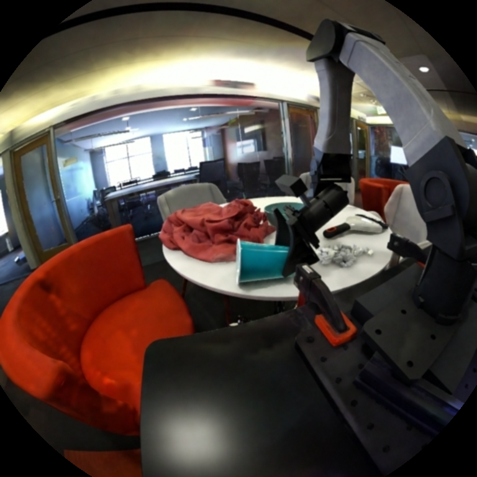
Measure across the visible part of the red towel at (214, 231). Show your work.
Physical size ≈ 36.6 cm
Opposite edges: (159, 238), (270, 225)
Apparent size = √((270 - 159)² + (238 - 225)²) = 112 px
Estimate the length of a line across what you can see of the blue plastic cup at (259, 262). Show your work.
Physical size ≈ 7.4 cm
Opposite edges: (257, 280), (263, 244)
Apparent size = √((263 - 257)² + (280 - 244)²) = 36 px
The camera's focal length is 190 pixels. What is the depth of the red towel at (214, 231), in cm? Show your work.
Depth = focal length × physical size / apparent size = 190 × 36.6 / 112 = 62.1 cm
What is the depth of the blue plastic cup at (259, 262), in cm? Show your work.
Depth = focal length × physical size / apparent size = 190 × 7.4 / 36 = 39.1 cm
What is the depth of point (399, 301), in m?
0.13
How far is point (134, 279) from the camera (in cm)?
90.1
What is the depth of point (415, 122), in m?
0.10
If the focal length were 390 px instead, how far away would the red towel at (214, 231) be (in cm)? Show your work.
Depth = focal length × physical size / apparent size = 390 × 36.6 / 112 = 127.4 cm
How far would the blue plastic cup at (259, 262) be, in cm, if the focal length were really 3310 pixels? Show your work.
Depth = focal length × physical size / apparent size = 3310 × 7.4 / 36 = 680.4 cm
